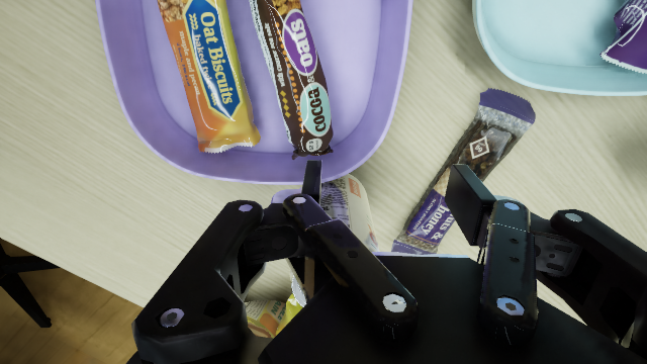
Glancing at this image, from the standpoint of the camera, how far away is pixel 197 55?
0.208 m

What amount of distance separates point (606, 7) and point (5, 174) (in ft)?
1.520

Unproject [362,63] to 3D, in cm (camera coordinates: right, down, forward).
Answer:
(2.7, -8.3, 23.6)

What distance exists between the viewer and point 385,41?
0.725ft

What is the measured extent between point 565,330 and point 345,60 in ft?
0.658

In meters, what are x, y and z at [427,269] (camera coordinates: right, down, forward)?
(0.029, 0.025, 0.095)

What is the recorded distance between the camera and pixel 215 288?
0.082m

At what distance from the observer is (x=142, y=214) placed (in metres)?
0.300

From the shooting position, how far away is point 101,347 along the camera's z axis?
1487mm

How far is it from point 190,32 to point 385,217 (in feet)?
0.679

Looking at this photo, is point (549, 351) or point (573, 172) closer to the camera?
point (549, 351)

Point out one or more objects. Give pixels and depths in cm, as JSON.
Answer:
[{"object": "snack bar", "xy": [278, 32], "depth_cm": 19.6}, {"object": "orange granola bar", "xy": [217, 62], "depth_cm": 21.0}]

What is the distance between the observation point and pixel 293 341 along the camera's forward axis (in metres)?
0.073

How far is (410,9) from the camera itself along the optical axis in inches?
7.68

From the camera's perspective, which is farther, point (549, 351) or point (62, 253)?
point (62, 253)

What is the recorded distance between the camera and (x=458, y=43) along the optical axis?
0.766 feet

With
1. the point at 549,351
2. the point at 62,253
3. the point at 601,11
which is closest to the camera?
the point at 549,351

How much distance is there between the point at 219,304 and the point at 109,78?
233 mm
